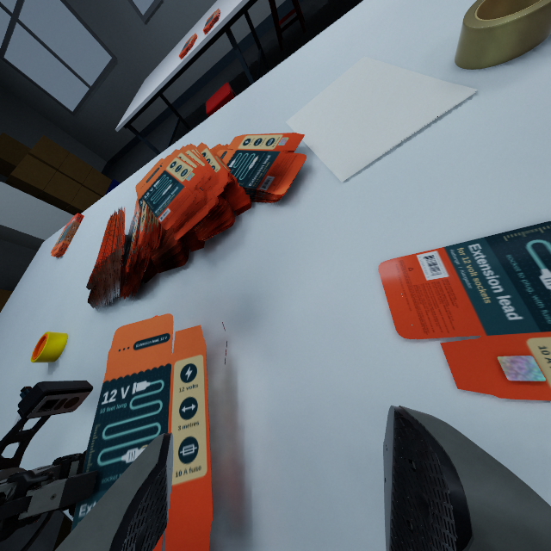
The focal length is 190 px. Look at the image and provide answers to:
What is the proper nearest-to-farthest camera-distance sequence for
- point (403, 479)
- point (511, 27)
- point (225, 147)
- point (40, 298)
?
point (403, 479) < point (511, 27) < point (225, 147) < point (40, 298)

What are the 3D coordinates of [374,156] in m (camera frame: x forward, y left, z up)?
(0.310, -0.165, 0.198)

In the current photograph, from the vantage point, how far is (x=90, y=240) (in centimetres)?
95.4

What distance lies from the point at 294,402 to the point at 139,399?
8.13 inches

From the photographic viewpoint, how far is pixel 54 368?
0.60 meters

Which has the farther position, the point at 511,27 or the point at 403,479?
the point at 511,27

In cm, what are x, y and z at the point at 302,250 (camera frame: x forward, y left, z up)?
(31.5, -4.6, 4.1)

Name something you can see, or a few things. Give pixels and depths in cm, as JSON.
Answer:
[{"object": "flat orange boxes", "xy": [262, 173], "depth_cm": 40.0}, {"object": "silver holographic sticker", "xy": [517, 363], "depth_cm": 16.1}, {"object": "white paper sheet", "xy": [373, 115], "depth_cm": 34.9}]

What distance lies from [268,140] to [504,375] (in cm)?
52.9

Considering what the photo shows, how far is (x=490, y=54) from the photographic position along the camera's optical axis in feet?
0.87

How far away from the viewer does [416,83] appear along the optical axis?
1.077 ft

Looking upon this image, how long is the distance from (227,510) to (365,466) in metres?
0.18

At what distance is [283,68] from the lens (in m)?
0.61

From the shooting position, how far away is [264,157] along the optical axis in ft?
1.37

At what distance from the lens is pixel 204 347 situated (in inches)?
10.85

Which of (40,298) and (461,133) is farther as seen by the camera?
(40,298)

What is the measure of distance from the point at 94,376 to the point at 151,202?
1.537ft

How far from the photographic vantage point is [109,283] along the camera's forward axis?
53.5 cm
